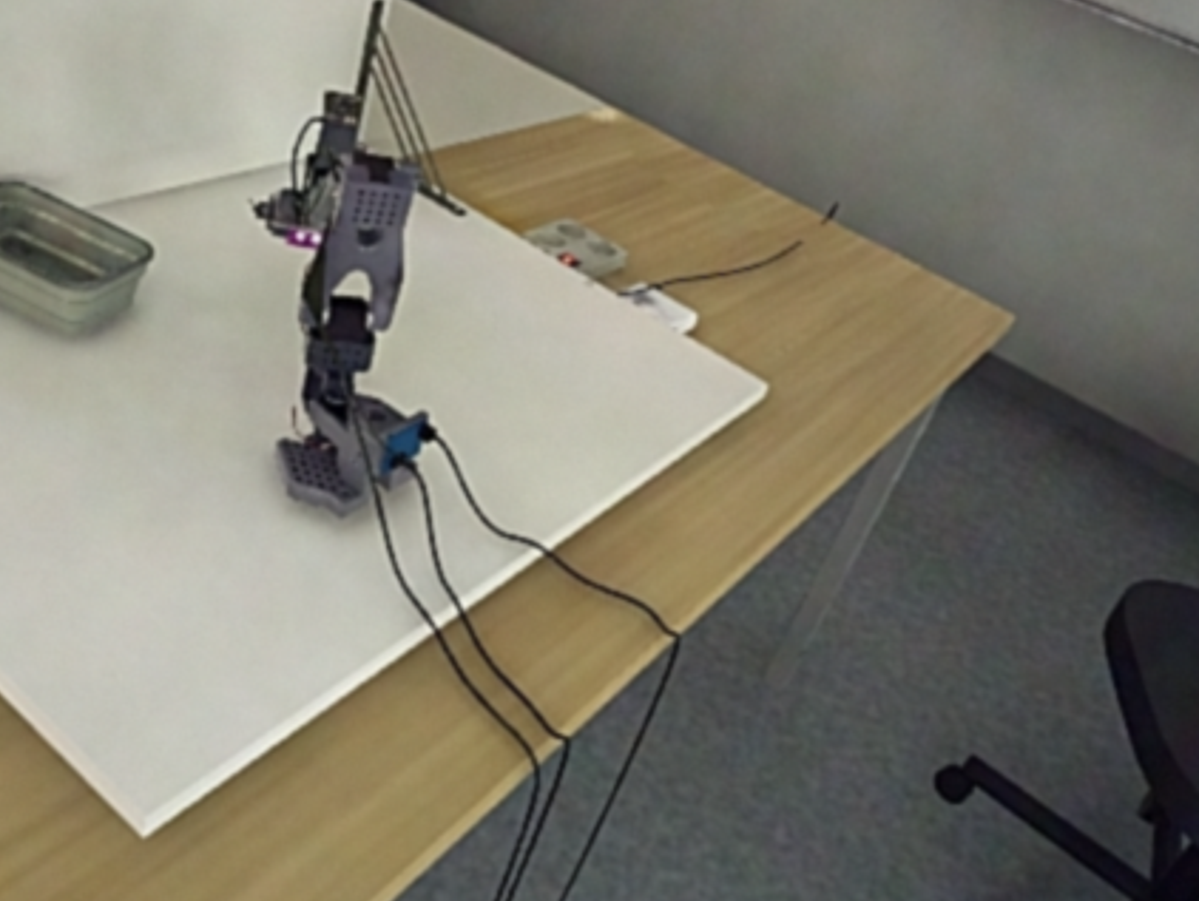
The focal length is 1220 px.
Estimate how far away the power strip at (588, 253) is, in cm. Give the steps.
True size ≈ 10.2 cm
Edge pixels: (542, 227), (616, 269)
Apparent size = √((616 − 542)² + (269 − 227)²) = 85 px
Depth = focal length × true size / apparent size = 1220 × 10.2 / 85 = 146.4 cm
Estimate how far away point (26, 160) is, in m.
1.14
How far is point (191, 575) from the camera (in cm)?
85.1
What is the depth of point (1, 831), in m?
0.68
